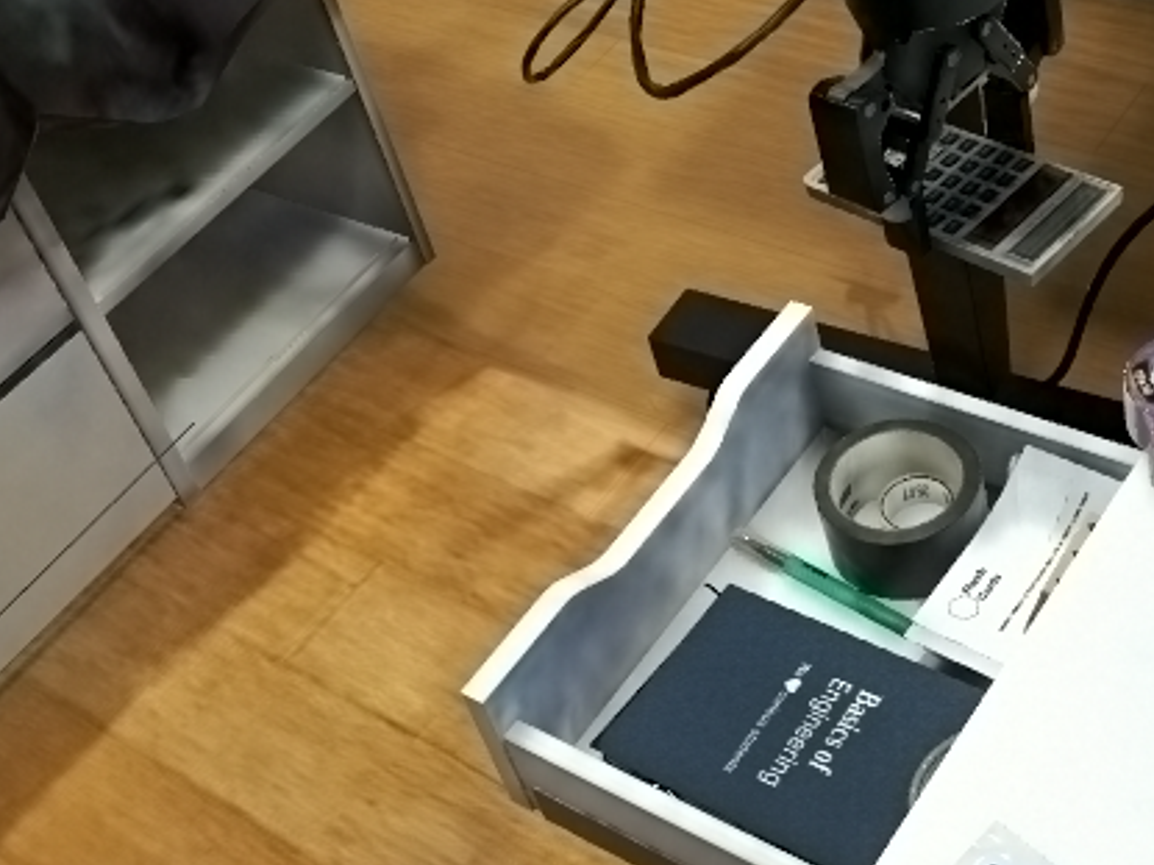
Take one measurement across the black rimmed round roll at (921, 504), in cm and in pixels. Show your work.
Physical span ~ 9.4 cm
Opposite edges: (823, 529), (984, 489)
Span in pixels = sqrt((984 - 823)**2 + (529 - 489)**2) = 166 px
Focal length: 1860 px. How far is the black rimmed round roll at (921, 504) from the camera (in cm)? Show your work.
Depth = focal length * physical span / span in pixels = 1860 * 9.4 / 166 = 105.3 cm
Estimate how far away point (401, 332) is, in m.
2.123
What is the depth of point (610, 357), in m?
2.024
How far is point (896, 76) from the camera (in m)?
0.765
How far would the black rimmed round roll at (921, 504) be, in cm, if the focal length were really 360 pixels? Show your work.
Depth = focal length * physical span / span in pixels = 360 * 9.4 / 166 = 20.4 cm
